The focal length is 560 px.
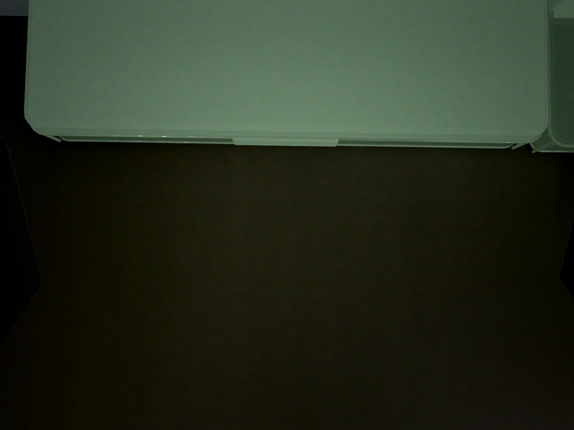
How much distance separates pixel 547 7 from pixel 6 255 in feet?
0.67

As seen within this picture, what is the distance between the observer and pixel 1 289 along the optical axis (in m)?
0.07

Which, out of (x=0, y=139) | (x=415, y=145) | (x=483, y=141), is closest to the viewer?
(x=0, y=139)

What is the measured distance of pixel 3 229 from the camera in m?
0.07

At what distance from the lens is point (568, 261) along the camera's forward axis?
7.5 centimetres

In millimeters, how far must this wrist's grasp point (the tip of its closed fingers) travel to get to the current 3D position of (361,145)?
153

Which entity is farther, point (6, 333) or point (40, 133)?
point (40, 133)

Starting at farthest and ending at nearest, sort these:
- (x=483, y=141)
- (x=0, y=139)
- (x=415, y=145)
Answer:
(x=415, y=145), (x=483, y=141), (x=0, y=139)

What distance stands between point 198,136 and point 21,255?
0.13m

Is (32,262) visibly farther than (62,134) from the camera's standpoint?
No

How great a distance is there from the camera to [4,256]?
0.225ft

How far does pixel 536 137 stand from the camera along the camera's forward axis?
201 millimetres

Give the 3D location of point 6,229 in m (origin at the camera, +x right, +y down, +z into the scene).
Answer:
(-0.035, 0.002, 0.069)

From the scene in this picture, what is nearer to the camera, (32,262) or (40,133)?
(32,262)

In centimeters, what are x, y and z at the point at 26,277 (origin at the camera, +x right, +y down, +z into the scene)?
(-3.5, 0.8, 7.4)

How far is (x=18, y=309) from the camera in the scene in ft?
0.24

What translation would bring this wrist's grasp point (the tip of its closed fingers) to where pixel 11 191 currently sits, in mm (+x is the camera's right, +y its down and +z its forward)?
(-36, -2, -3)

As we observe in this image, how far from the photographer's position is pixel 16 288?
0.07 metres

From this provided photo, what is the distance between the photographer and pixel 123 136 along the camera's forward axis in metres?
0.20

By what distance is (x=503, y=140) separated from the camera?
20.1 cm

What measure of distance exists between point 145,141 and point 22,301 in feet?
0.51

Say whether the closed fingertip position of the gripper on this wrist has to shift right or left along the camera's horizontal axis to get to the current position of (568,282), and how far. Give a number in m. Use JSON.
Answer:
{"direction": "right", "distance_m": 0.036}

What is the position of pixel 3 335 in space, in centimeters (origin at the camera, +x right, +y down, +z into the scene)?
(-3.5, 1.5, 6.8)
